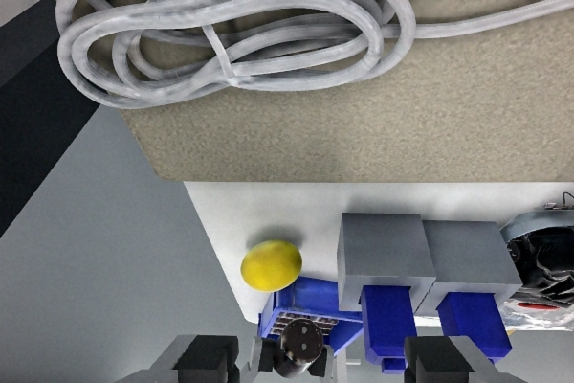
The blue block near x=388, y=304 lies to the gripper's right.
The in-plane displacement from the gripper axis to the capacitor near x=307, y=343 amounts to 0.8 cm left and 6.1 cm down.
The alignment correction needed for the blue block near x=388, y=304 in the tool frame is 6.9 cm right and 8.7 cm down.
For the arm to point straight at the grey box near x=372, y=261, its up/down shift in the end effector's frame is 4.6 cm down.
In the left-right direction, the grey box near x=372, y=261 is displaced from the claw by 5.4 cm right.
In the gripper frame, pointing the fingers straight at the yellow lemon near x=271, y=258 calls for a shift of 5.7 cm left and 5.5 cm down.
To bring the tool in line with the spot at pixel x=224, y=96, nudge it left.
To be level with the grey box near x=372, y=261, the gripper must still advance 25.4 cm.
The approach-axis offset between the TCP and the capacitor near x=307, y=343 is 11.9 cm.
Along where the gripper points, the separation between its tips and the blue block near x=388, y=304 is 24.5 cm.
